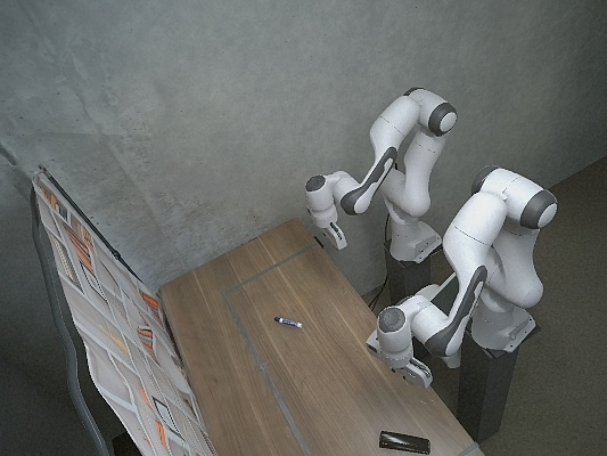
From where the picture was taken, the black stapler at column 398, row 441 is about 1.40 metres away.
In this image, the depth of the surface at column 499, row 432 is roughly 2.20 metres.
Measured from the camera, the farther of the surface at column 437, row 168 and the surface at column 494, row 200 is the surface at column 437, row 168.
The scene depth at the surface at column 248, row 198 is 2.08 metres.
The distance between the camera and the surface at column 317, row 98 comes out to 1.94 metres.
The surface at column 344, row 306 sits 1.85 metres from the camera.
